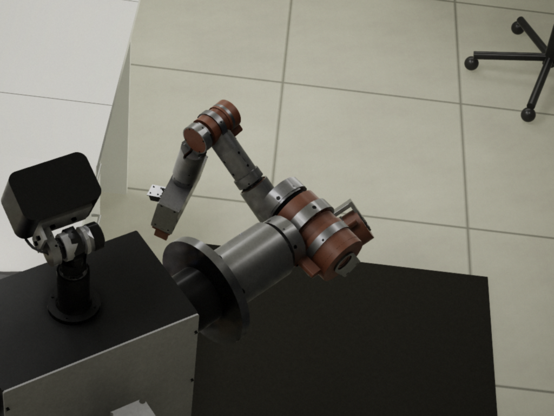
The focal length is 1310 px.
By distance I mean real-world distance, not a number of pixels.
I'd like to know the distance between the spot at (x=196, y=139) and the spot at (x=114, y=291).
0.60 m
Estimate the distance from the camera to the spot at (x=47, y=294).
1.77 m
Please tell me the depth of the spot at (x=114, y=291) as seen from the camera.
1.78 m
